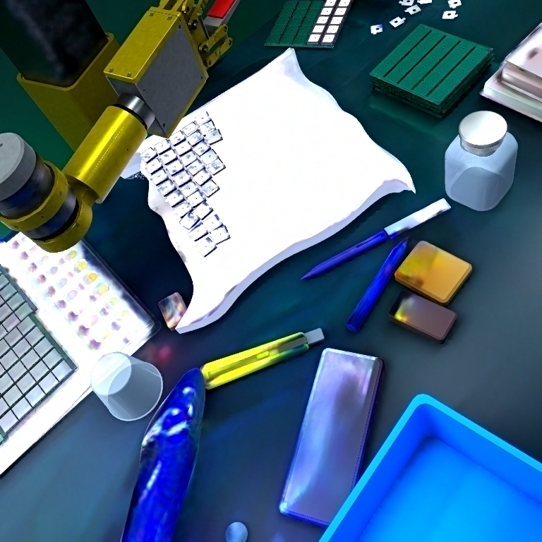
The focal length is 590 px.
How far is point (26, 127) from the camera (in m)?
2.293
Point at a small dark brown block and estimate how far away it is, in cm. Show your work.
Pixel: (425, 321)
Edges: (394, 302), (451, 330)
Apparent span = sqrt((451 - 394)**2 + (330 - 302)**2) = 64 px
Real span ~ 6.8 cm
Distance from the camera = focal length * real span / apparent span = 590 * 6.8 / 64 = 62.7 cm
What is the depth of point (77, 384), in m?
0.724
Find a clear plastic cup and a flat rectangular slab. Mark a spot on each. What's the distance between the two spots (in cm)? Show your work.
Clear plastic cup: at (125, 375), depth ~ 65.2 cm
Flat rectangular slab: at (332, 454), depth ~ 60.2 cm
Gap in the image plane ~ 23.7 cm
Depth gap = 65.2 - 60.2 = 5.0 cm
Straight-line distance = sqrt(gap in the image plane**2 + depth gap**2) = sqrt(23.7**2 + 5.0**2) = 24.2 cm
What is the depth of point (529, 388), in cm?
59.5
